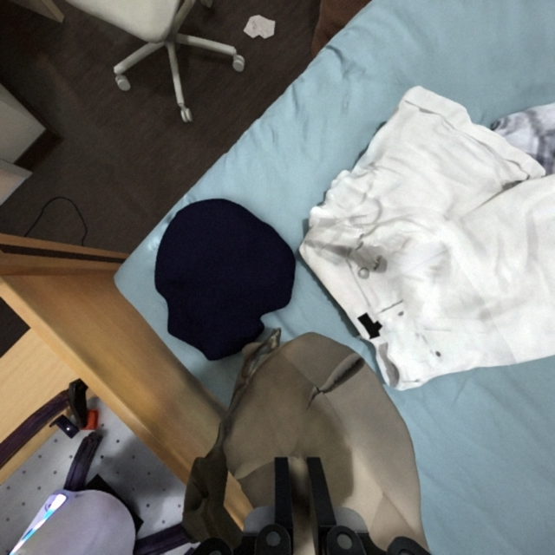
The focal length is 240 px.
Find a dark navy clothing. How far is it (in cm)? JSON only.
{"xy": [224, 267], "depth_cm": 38.3}
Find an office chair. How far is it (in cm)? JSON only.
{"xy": [149, 22], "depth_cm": 85.2}
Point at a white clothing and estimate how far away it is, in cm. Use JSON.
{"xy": [414, 264], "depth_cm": 35.6}
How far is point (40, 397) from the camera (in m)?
0.440
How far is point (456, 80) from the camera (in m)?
0.467
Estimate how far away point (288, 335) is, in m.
0.454
